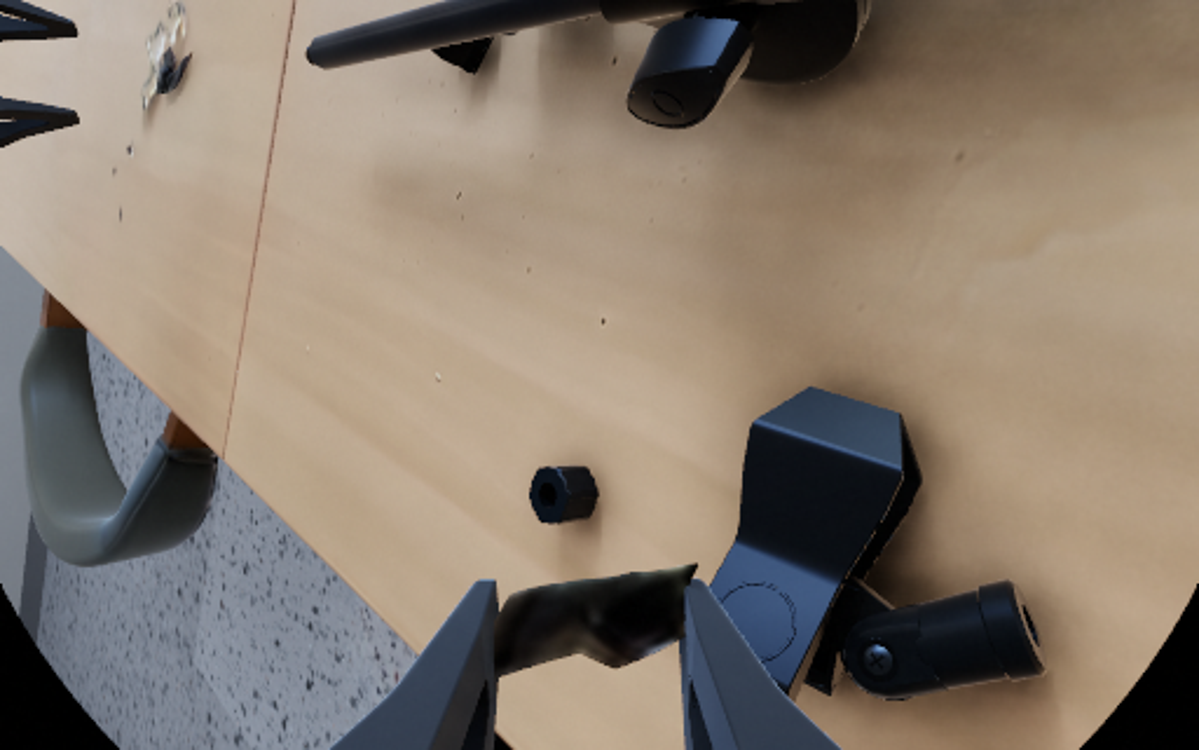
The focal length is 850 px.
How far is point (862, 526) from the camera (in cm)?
20.7
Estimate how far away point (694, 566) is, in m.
0.128
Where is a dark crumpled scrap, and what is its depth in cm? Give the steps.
Pixel: (581, 622)
Edge pixels: (590, 579), (601, 662)
Size in pixels = sqrt((601 - 590)**2 + (662 - 579)**2) = 84 px
Real size ~ 1.2 cm
Distance from the camera = focal length * real size / size in pixels = 850 * 1.2 / 84 = 12.1 cm
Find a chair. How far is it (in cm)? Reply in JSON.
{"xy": [179, 479], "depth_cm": 80.0}
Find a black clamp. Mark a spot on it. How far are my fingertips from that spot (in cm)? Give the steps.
Where the fingertips would meet: at (589, 606), depth ~ 13.6 cm
Black clamp: at (823, 619), depth ~ 20.4 cm
Forward = object depth - fingertip depth = 20.4 - 13.6 = 6.8 cm
Right of the fingertips ~ 5.5 cm
Down from the fingertips ~ 2.2 cm
Distance = sqrt(forward**2 + right**2 + down**2) = sqrt(6.8**2 + 5.5**2 + 2.2**2) = 9.0 cm
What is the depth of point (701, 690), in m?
0.111
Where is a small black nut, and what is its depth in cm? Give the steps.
Pixel: (553, 488)
Edge pixels: (529, 497), (599, 491)
Size in pixels = sqrt((599 - 529)**2 + (497 - 491)**2) = 70 px
Real size ~ 2.5 cm
Distance from the camera = focal length * real size / size in pixels = 850 * 2.5 / 70 = 30.4 cm
